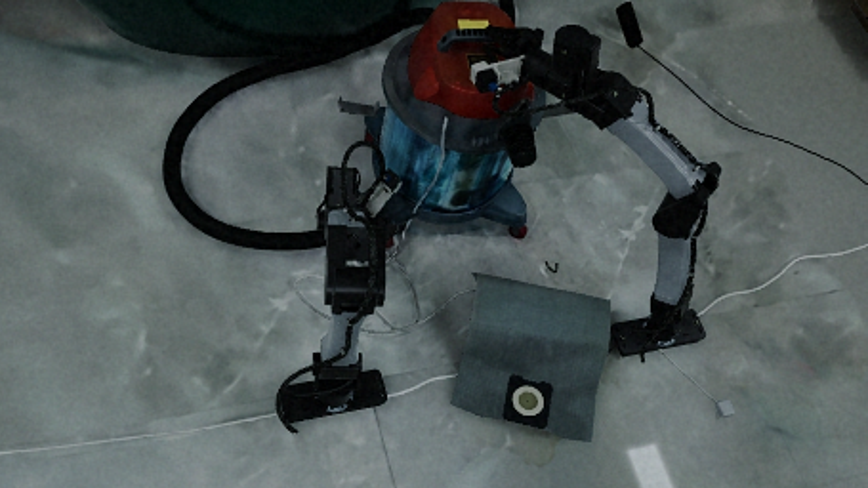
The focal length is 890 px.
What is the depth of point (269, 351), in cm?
174.2
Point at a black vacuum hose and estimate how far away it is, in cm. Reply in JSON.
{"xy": [250, 237], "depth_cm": 182.2}
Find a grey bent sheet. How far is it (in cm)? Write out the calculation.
Location: (506, 372)
Endpoints: (465, 345), (602, 370)
Size in the image = √((602 − 465)² + (370 − 345)²) = 139 px
True size ≈ 27.7 cm
Distance = focal length × true size / size in the image = 890 × 27.7 / 139 = 177.4 cm
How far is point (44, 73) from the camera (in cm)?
200.6
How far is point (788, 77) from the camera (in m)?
2.327
